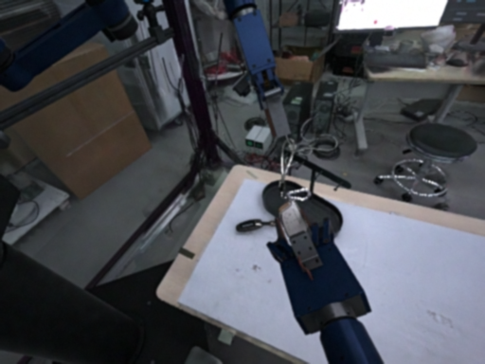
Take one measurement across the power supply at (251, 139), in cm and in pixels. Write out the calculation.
True size ≈ 24.7 cm
Opposite edges: (248, 153), (256, 125)
Size in the image = √((256 − 248)² + (153 − 125)²) = 29 px
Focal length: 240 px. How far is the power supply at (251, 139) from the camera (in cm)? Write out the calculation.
Depth = focal length × true size ÷ size in the image = 240 × 24.7 ÷ 29 = 204.4 cm
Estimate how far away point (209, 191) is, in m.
1.805
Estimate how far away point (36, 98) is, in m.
0.856
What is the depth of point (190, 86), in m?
1.521
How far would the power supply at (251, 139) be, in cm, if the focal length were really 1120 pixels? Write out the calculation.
Depth = focal length × true size ÷ size in the image = 1120 × 24.7 ÷ 29 = 953.9 cm
